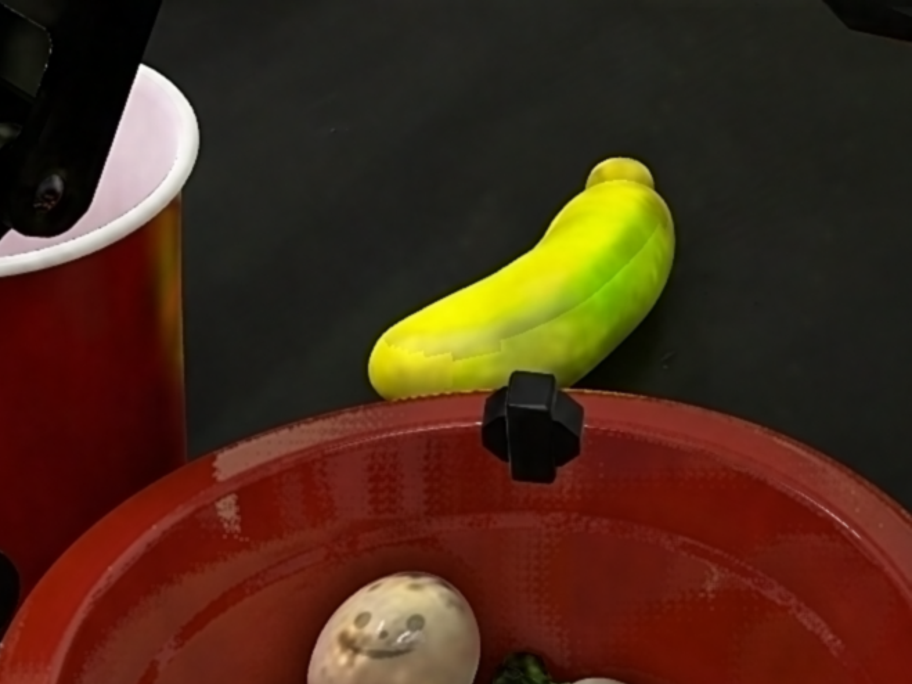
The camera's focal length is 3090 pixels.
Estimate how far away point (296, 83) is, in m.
0.77
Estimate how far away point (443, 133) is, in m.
0.75
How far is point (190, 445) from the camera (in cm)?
66.4
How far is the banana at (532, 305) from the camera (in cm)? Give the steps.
True size ≈ 2.8 cm
Endpoints: (503, 268), (585, 373)
Size in pixels = sqrt((585 - 503)^2 + (373 - 268)^2) = 133 px
Depth = focal length * true size / size in pixels = 3090 * 2.8 / 133 = 65.1 cm
